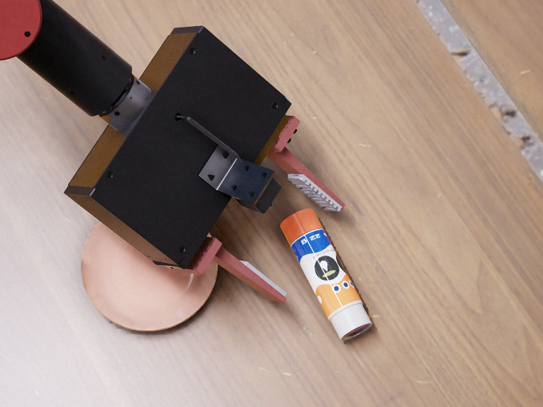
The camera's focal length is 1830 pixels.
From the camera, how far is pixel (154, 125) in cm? 121 cm
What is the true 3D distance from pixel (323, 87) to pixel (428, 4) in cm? 10 cm
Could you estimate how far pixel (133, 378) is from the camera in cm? 130 cm
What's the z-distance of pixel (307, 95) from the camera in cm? 137 cm
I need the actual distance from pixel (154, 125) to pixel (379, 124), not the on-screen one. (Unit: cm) 22 cm
